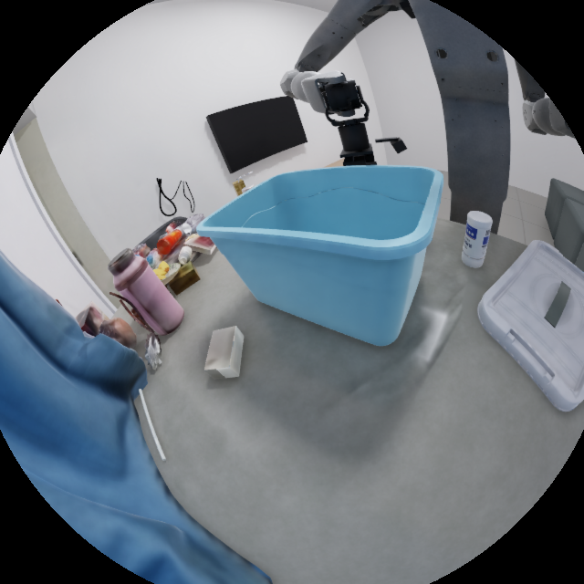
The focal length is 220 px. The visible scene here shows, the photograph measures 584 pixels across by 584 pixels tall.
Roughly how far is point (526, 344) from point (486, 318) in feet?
0.224

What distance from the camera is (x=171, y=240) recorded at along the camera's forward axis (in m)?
0.573

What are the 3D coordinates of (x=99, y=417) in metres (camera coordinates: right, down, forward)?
(-0.257, 0.167, 0.182)

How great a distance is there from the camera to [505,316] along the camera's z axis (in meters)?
0.200

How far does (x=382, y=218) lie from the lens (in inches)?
12.45

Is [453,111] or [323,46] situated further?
[323,46]

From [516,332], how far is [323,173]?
0.369 meters

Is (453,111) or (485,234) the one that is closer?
(485,234)

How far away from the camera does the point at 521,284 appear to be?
0.216 metres

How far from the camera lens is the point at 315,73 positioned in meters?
0.370

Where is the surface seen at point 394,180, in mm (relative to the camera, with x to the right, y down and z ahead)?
(146, -159, 265)

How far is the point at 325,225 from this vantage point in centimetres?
39.9

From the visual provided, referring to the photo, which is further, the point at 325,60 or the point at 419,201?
the point at 325,60

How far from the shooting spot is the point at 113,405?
23.1 centimetres

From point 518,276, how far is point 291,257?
37.0 centimetres

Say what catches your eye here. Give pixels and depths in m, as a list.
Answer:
- pink thermos flask (156, 302): 0.360 m
- light blue storage box (356, 234): 0.369 m
- white carton (220, 354): 0.292 m
- white pill bottle (478, 235): 0.249 m

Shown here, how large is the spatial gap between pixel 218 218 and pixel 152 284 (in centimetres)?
17.5

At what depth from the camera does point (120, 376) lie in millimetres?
272
